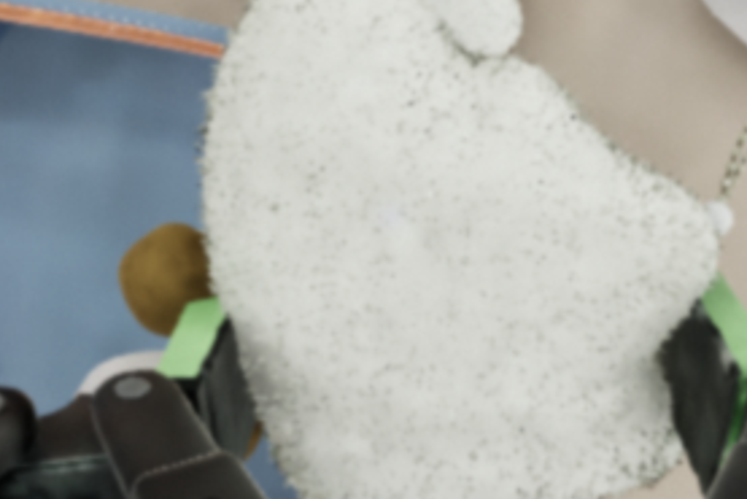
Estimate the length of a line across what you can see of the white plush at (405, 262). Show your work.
Real size ≈ 7.4 cm
Edges: (200, 182), (660, 363)
Apparent size = sqrt((660 - 200)^2 + (363 - 182)^2) = 494 px
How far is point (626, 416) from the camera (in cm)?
12.7
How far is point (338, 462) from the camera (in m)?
0.126
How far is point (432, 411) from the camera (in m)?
0.118
